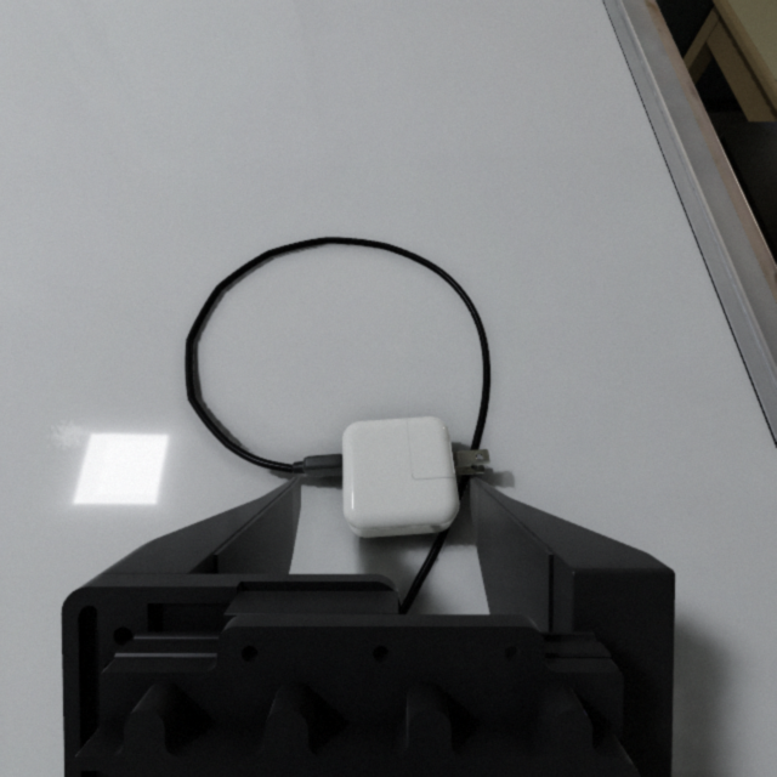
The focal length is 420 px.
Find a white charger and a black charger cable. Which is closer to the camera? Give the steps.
White charger: pixel (393, 460), depth ≈ 16.9 cm
Black charger cable: pixel (268, 253), depth ≈ 24.4 cm
Depths: 16.9 < 24.4
Closer: white charger
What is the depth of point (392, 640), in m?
0.064
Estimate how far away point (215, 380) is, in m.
0.216
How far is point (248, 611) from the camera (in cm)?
7.0
